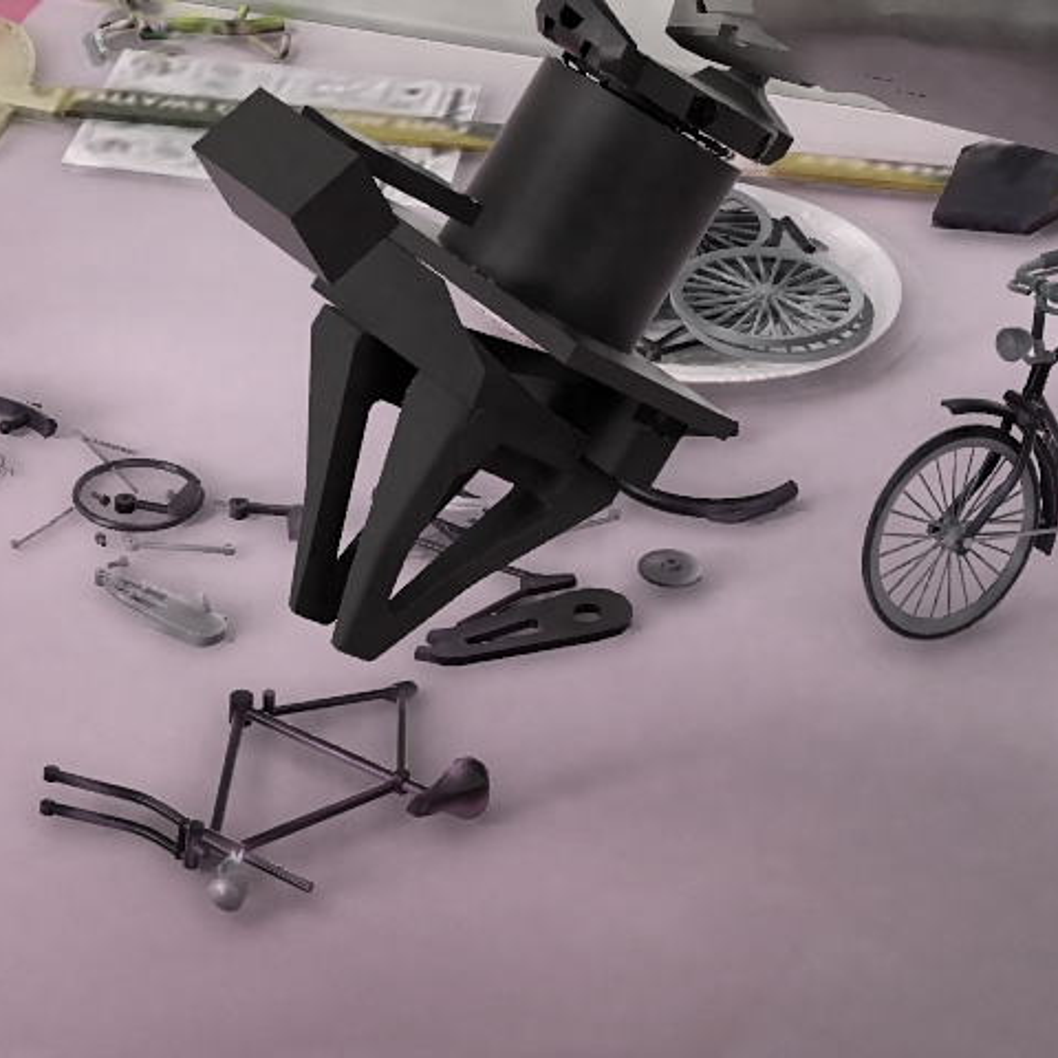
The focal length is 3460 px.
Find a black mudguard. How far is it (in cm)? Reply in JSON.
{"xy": [715, 510], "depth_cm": 105.2}
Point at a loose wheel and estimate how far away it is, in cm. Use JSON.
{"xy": [684, 311], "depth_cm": 112.7}
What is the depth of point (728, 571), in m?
1.031
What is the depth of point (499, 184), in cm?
84.8
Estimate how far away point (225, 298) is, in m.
1.162
